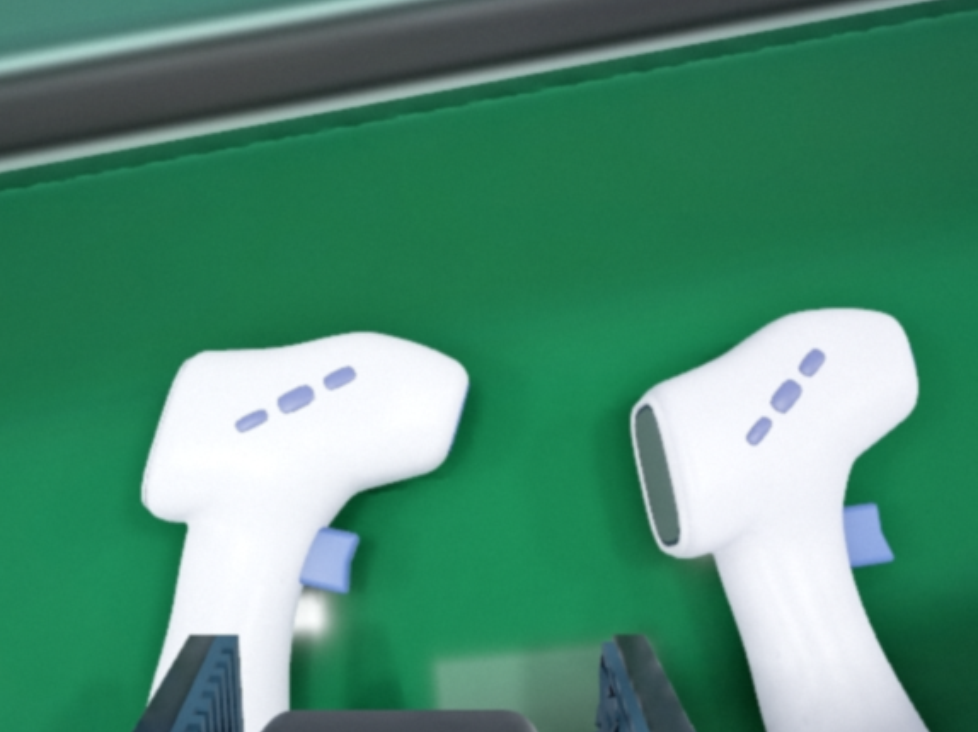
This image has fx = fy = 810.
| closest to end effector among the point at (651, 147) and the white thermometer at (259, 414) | The white thermometer at (259, 414). |
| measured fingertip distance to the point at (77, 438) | 168 millimeters. |
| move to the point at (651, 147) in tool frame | Right by 84 millimeters, up by 103 millimeters, forward by 177 millimeters. |
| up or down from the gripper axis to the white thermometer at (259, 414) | Up. |
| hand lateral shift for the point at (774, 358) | Right by 103 millimeters. |
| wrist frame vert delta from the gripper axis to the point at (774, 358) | Up by 40 millimeters. |
